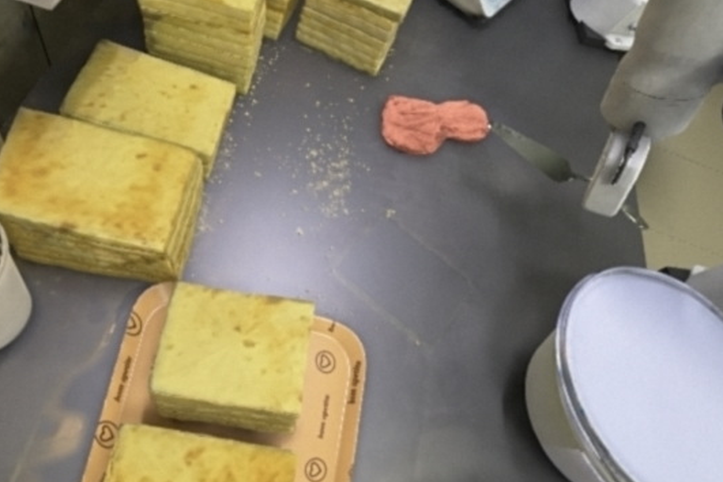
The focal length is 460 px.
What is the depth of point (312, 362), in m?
0.517
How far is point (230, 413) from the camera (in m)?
0.425
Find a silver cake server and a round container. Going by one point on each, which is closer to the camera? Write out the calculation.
Silver cake server: at (550, 161), depth ≈ 62.5 cm
Round container: at (674, 365), depth ≈ 49.1 cm
Compare the depths: 49.1 < 62.5
Closer: round container
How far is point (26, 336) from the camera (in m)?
0.465
